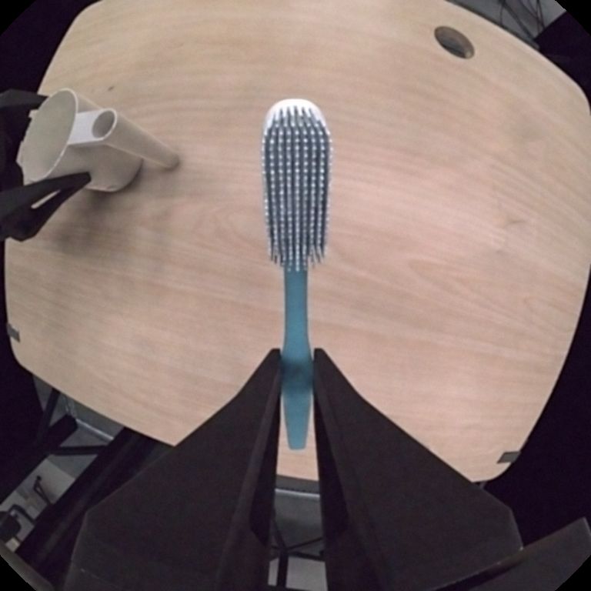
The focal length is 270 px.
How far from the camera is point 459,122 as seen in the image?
0.602ft

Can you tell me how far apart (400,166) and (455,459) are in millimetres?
334

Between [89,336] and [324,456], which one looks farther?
[89,336]

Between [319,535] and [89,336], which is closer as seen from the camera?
[89,336]

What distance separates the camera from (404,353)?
0.228 m

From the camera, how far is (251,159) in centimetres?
20.3

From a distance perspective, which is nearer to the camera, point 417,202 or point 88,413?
point 417,202

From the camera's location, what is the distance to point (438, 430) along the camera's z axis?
0.243 meters

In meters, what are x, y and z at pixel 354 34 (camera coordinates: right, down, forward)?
(0.057, -0.253, 0.171)

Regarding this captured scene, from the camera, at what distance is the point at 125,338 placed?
0.241 meters

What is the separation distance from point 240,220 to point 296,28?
20.8 centimetres

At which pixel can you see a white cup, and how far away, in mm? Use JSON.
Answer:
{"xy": [121, 146], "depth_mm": 131}

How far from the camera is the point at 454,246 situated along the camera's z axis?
0.679 ft

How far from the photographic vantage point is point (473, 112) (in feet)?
0.589

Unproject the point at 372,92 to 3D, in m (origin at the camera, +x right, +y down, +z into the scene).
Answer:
(0.068, -0.178, 0.185)

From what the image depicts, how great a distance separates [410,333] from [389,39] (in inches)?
11.41

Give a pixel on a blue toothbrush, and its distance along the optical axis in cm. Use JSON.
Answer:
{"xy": [288, 170], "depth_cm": 3.4}

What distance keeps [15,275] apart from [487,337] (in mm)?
596

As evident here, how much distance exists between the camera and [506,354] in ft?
0.731
